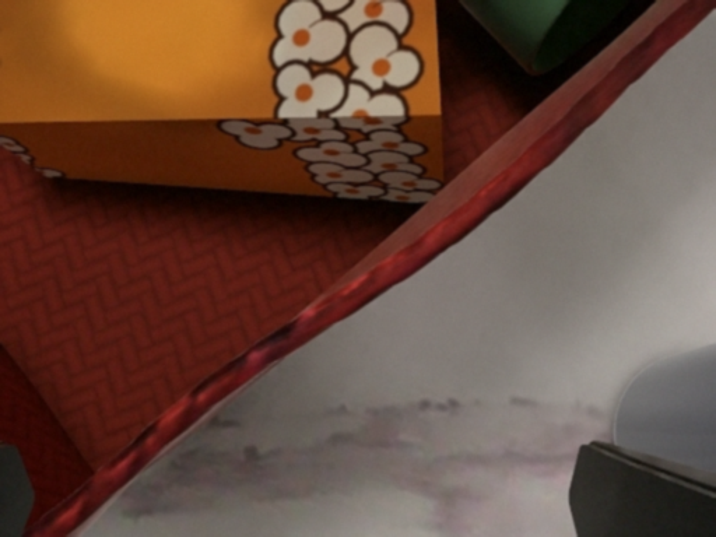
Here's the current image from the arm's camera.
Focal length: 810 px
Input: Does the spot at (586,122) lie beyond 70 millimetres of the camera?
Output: yes
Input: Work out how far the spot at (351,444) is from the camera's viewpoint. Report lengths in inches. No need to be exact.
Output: around 13 inches
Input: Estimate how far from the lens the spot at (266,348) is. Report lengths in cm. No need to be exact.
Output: around 17 centimetres
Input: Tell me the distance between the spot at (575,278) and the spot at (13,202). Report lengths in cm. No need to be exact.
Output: around 24 centimetres
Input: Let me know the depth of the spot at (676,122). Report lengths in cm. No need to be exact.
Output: around 35 centimetres
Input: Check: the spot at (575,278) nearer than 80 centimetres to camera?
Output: yes
